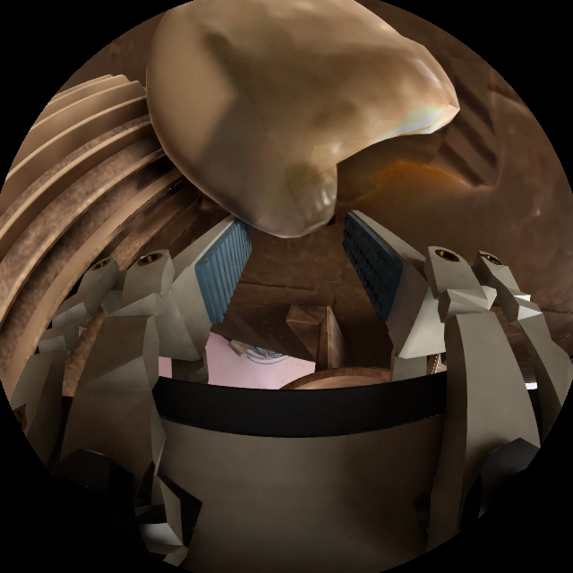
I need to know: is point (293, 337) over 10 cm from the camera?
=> yep
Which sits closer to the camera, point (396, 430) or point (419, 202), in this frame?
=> point (396, 430)
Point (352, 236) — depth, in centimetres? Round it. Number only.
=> 8
